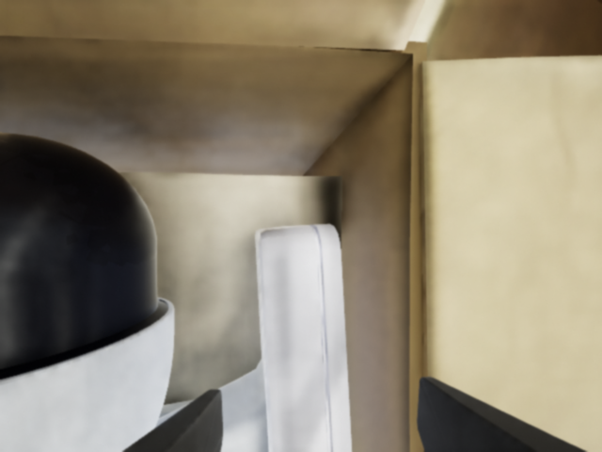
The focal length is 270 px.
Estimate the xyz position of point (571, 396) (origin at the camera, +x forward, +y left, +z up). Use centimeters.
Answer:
(10.6, -10.5, -6.6)

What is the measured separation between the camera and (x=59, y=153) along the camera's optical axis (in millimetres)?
108

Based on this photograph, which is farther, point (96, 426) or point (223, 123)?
point (223, 123)

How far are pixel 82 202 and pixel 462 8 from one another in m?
0.834

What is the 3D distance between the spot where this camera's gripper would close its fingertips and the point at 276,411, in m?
0.034

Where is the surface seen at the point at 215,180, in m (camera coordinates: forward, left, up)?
(0.179, 0.056, 0.030)

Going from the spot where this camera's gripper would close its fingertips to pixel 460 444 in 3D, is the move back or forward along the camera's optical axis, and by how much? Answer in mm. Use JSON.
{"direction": "back", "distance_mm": 18}

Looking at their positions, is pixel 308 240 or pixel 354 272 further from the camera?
pixel 354 272

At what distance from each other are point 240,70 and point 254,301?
0.448ft

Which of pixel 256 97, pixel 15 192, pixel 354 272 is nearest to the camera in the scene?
pixel 15 192

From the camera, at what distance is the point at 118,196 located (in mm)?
117

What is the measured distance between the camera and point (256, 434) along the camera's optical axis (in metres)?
0.118

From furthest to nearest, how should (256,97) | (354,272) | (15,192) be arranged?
(354,272) > (256,97) > (15,192)

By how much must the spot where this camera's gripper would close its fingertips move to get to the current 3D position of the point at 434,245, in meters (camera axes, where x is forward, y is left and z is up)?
(0.032, -0.044, 0.038)

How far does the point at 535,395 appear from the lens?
0.343 ft

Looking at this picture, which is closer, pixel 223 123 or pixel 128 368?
pixel 128 368

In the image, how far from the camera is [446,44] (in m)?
0.610

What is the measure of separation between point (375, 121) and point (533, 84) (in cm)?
5.8

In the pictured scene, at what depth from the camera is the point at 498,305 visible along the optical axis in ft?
0.335

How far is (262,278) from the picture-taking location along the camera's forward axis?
94 millimetres

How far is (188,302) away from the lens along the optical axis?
0.588 feet

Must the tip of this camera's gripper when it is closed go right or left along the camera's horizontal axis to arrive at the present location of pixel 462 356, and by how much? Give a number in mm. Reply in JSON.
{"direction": "right", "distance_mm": 56}

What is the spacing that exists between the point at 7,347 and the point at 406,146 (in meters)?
0.149

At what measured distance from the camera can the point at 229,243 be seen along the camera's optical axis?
0.182m

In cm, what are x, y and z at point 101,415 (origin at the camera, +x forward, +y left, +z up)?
(9.6, 7.1, -6.7)

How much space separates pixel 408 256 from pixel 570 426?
0.093 meters

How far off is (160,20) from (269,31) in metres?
0.033
